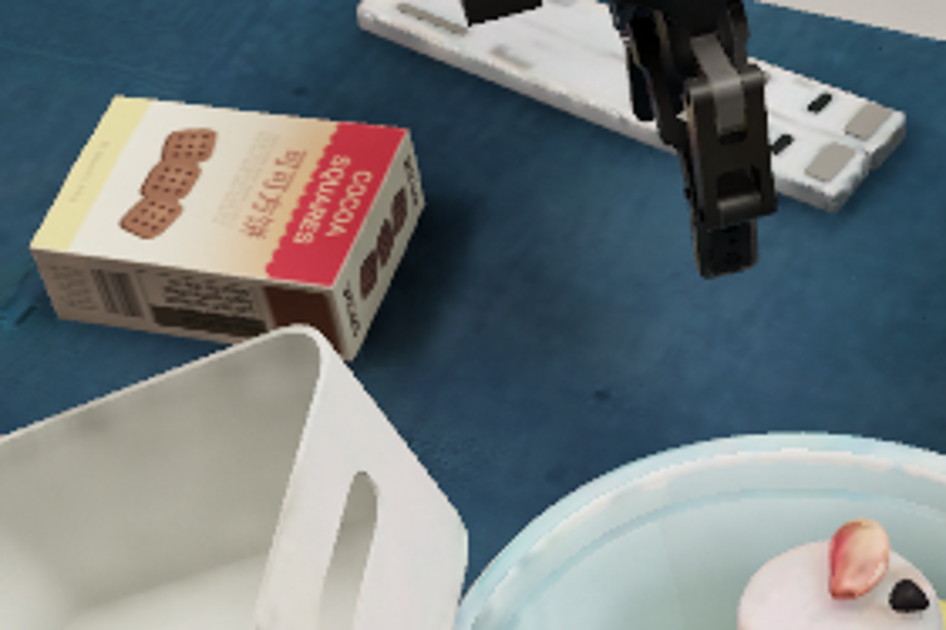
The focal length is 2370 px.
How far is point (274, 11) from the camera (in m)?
1.21
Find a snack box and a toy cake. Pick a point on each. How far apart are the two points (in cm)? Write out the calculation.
Snack box: pixel (250, 203), depth ~ 104.9 cm
Toy cake: pixel (802, 611), depth ~ 78.8 cm
Gap across the image ~ 24.5 cm
Depth gap = 104.9 - 78.8 = 26.1 cm
Distance = sqrt(gap across the image**2 + depth gap**2) = sqrt(24.5**2 + 26.1**2) = 35.8 cm
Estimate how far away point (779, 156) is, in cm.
104.3
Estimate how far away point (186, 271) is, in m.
1.03
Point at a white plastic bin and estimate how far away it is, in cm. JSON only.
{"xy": [95, 571], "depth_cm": 94.6}
